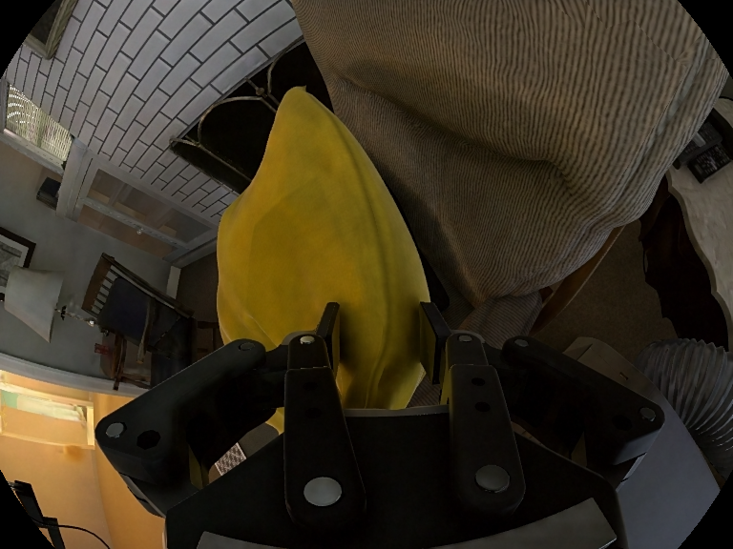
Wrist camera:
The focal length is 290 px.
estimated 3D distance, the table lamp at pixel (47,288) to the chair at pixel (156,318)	759 millimetres
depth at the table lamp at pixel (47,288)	822 millimetres
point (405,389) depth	106 millimetres
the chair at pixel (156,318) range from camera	1068 millimetres
